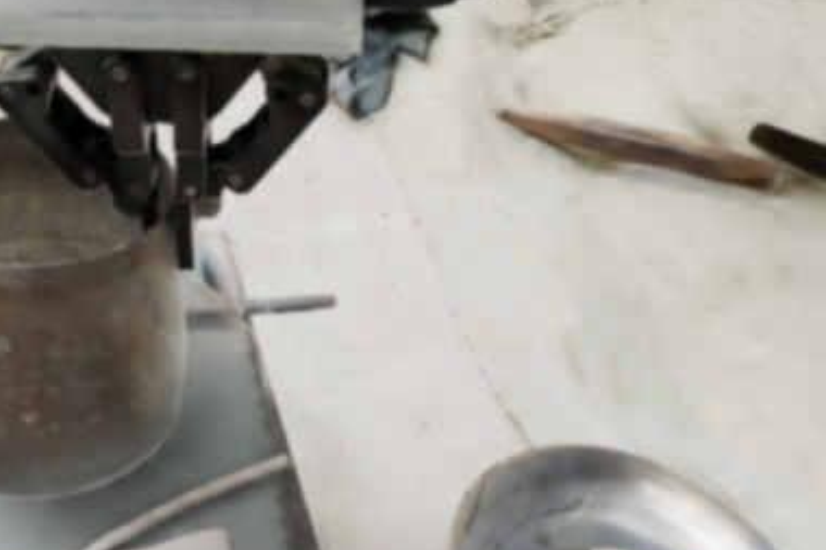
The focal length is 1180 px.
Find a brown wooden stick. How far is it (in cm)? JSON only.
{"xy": [611, 146], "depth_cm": 123.7}
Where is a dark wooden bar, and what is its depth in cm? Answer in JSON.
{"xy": [805, 153], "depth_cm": 121.6}
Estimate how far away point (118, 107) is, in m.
0.44
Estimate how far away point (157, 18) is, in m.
0.32
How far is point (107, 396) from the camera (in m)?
0.47
